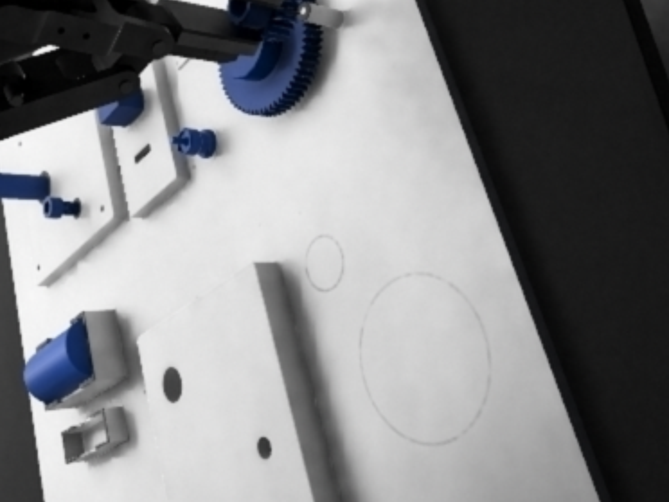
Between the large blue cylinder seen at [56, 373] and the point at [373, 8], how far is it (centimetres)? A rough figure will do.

roughly 27 cm

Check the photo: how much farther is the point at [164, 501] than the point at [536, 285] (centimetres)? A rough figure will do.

roughly 15 cm

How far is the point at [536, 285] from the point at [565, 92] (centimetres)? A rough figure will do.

roughly 6 cm

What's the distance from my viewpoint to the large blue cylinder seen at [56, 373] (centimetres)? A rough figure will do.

roughly 47 cm

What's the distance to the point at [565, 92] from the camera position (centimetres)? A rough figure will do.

roughly 29 cm

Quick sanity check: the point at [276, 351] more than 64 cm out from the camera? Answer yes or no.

no

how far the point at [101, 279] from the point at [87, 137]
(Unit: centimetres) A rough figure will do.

roughly 8 cm

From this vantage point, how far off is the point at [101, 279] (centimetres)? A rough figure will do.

roughly 50 cm

